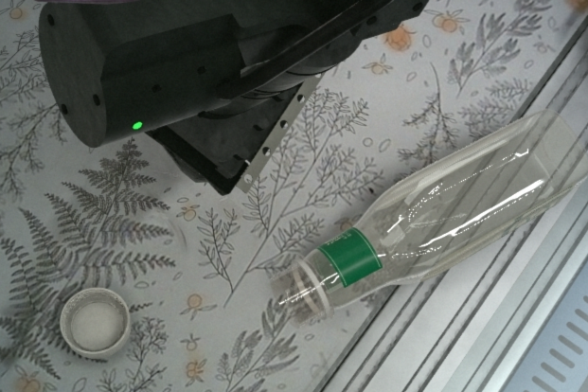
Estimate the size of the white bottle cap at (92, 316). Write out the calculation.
Physical size ~ 4.2 cm
Endpoints: (80, 291), (111, 355)
Size in the image = sqrt((111 - 80)**2 + (355 - 291)**2) = 71 px
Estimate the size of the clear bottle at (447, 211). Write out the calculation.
Physical size ~ 21.2 cm
Endpoints: (281, 310), (575, 135)
Size in the image = sqrt((575 - 281)**2 + (310 - 135)**2) = 342 px
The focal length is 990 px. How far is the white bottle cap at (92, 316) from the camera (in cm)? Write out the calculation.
Depth = focal length * physical size / size in the image = 990 * 4.2 / 71 = 58.6 cm
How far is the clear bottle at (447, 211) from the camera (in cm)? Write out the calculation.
Depth = focal length * physical size / size in the image = 990 * 21.2 / 342 = 61.4 cm
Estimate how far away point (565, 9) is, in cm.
72.4
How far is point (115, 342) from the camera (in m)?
0.593
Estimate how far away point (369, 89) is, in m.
0.681
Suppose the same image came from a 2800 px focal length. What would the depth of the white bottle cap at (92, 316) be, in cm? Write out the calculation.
Depth = focal length * physical size / size in the image = 2800 * 4.2 / 71 = 165.6 cm
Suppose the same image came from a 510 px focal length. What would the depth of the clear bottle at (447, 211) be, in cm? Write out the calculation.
Depth = focal length * physical size / size in the image = 510 * 21.2 / 342 = 31.6 cm
